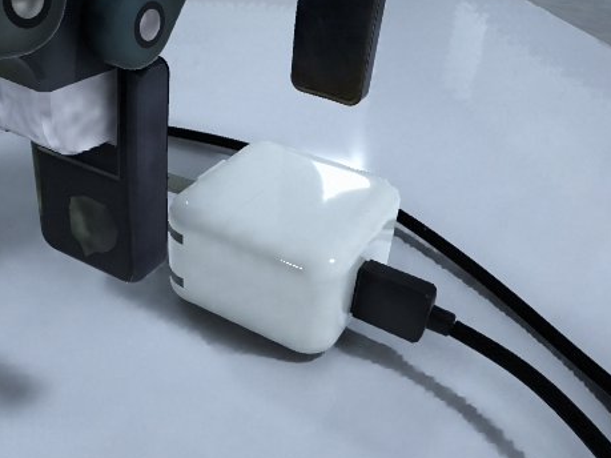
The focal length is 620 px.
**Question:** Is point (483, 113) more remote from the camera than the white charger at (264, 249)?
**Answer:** yes

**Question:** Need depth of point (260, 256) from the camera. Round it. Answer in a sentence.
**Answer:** I'd estimate 0.13 meters.

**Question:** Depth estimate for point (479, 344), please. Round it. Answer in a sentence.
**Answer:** It's 0.13 meters away.

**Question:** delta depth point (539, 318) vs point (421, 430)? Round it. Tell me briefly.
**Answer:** 0.03 meters.

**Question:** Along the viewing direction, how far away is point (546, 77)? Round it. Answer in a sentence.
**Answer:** It's roughly 0.31 meters from the lens.

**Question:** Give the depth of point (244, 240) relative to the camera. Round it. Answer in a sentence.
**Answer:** Its depth is about 0.13 meters.

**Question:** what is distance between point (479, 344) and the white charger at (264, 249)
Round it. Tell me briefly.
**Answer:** Just about 0.05 meters.

